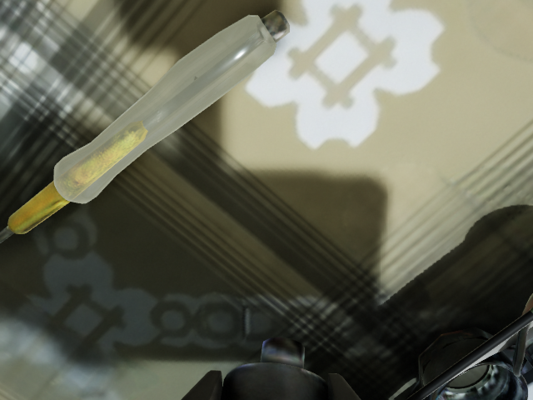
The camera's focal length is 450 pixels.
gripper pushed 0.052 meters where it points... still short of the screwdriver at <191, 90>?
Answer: no
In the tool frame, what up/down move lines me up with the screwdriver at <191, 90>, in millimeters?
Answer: It's 69 millimeters up.
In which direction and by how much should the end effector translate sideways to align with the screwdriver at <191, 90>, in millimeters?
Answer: Maybe 23 millimeters to the left.
